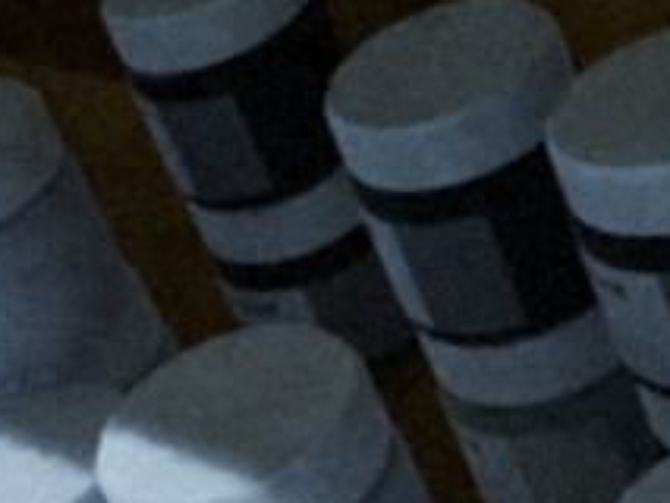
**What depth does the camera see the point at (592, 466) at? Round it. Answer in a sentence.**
From the look of it, the point at (592, 466) is 49 cm from the camera.

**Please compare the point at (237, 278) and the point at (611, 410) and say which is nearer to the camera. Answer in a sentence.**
Out of the point at (237, 278) and the point at (611, 410), closest to the camera is the point at (611, 410).

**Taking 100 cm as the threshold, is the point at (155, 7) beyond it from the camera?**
no

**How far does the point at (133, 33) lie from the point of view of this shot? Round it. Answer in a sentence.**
From the look of it, the point at (133, 33) is 53 cm from the camera.

